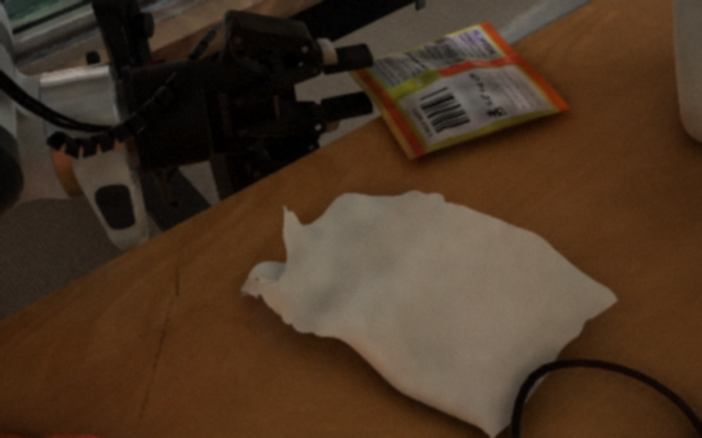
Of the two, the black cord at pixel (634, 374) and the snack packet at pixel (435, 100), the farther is the snack packet.
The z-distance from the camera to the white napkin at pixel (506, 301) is 422mm.
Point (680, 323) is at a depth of 445mm.
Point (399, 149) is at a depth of 561mm.
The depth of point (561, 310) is 419mm.
